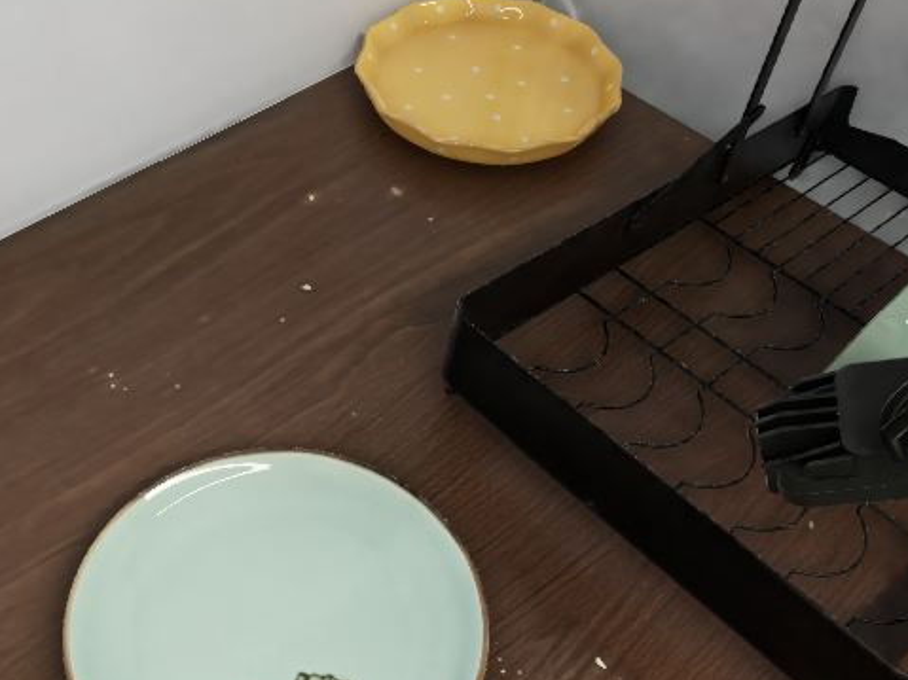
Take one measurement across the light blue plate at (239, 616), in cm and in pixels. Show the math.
Real span ≈ 20.0 cm
Edges: (63, 637), (488, 637)
Span in pixels = 488 - 63 = 425 px
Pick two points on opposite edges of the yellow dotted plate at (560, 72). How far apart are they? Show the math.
Real span ≈ 19.2 cm
Edges: (360, 79), (621, 79)
Span in pixels = 621 - 360 = 261 px
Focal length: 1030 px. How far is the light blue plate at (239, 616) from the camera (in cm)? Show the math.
Depth = focal length · real span / span in pixels = 1030 · 20.0 / 425 = 48.5 cm
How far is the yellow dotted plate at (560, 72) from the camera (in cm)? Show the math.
Depth = focal length · real span / span in pixels = 1030 · 19.2 / 261 = 75.8 cm
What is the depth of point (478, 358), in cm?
53.8
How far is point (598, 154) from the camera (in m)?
0.741
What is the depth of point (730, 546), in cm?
46.6
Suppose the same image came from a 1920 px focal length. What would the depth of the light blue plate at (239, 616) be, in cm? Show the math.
Depth = focal length · real span / span in pixels = 1920 · 20.0 / 425 = 90.4 cm
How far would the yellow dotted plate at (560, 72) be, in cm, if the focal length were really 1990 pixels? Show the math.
Depth = focal length · real span / span in pixels = 1990 · 19.2 / 261 = 146.4 cm
